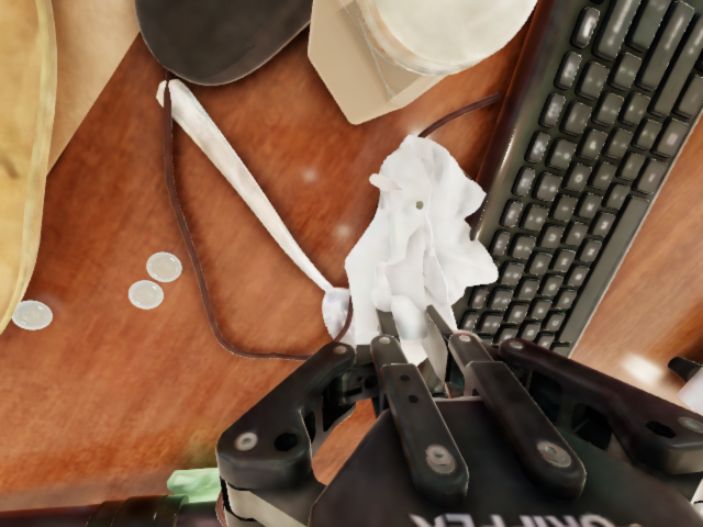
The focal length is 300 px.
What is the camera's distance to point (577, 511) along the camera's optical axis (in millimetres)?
60

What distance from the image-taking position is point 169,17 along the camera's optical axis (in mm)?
124

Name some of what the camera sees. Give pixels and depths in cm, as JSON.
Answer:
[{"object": "crumpled white paper", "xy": [437, 265], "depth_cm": 15.7}, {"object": "small clear disc", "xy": [42, 315], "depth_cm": 17.2}]

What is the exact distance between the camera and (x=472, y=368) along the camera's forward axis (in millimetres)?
98

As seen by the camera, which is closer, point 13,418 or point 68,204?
point 68,204

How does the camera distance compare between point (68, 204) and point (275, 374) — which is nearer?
point (68, 204)

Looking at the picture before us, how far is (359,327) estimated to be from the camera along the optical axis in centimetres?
17.0

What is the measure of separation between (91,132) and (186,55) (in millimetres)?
66

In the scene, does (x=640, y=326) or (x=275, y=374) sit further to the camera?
(x=640, y=326)

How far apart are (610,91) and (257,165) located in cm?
20.1

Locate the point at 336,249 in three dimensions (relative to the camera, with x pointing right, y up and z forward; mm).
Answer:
(-10, 9, 195)

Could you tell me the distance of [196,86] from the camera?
0.151 metres

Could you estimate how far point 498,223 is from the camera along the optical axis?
0.183 m

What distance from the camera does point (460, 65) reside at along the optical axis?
0.236ft

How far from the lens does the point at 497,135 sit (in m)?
0.174

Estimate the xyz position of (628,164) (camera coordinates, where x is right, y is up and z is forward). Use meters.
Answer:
(0.172, 0.062, 0.186)

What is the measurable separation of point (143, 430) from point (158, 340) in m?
0.082

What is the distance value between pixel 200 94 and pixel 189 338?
148mm
